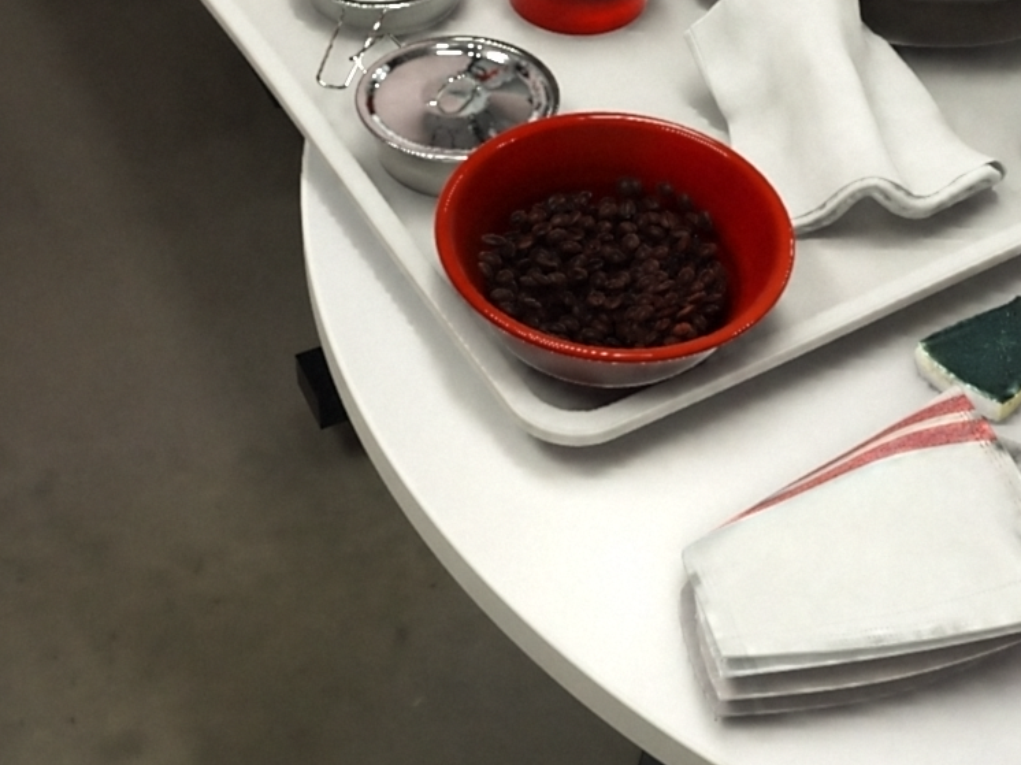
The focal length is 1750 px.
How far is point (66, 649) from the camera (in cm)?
152.1
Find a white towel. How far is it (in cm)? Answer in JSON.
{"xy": [794, 60], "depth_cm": 89.5}
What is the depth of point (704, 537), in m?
0.717
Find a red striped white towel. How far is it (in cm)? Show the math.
Position in the image: (812, 580)
Edges: (824, 463), (916, 688)
Apparent span = sqrt((916 - 824)^2 + (688 - 463)^2) = 243 px
Real span: about 9.9 cm
Distance = focal length * real span / apparent span = 1750 * 9.9 / 243 = 71.3 cm
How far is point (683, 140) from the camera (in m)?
0.843
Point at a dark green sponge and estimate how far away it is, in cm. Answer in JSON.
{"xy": [1010, 363], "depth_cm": 80.6}
